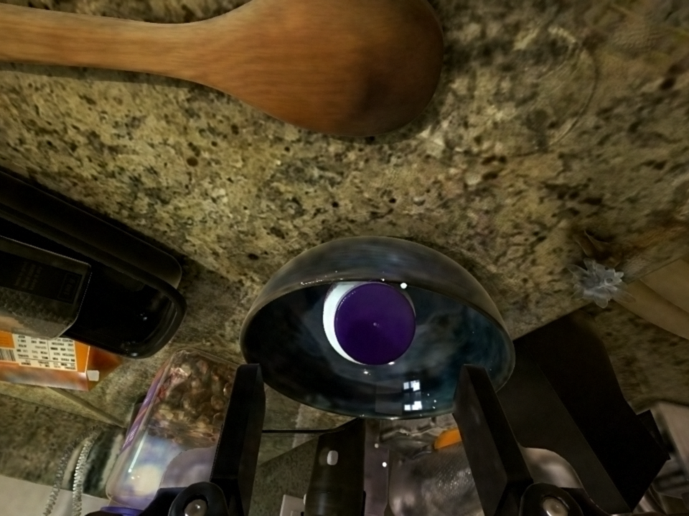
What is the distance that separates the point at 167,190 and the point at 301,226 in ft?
0.308

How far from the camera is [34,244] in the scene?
31.0cm

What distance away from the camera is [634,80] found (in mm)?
181

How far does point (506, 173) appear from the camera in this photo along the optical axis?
0.223 meters

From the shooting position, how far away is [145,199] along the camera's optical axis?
10.53 inches

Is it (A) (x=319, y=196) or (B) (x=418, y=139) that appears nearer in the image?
(B) (x=418, y=139)

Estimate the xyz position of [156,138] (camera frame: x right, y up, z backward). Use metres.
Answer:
(-0.113, 0.072, -0.230)

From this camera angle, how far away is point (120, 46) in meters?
0.171

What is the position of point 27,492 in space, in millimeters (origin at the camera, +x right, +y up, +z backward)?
(-498, -368, -592)

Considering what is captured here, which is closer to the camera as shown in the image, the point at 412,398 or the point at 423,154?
the point at 423,154

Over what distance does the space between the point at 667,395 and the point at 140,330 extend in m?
0.743

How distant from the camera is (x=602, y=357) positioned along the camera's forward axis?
44.3 centimetres

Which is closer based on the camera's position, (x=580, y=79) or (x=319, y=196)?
(x=580, y=79)

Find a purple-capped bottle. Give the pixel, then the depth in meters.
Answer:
(361, 322), 0.186 meters

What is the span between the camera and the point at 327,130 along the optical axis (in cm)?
19.0

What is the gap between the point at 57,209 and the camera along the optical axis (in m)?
0.263

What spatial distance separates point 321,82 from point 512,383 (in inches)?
13.98

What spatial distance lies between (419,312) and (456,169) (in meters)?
0.128
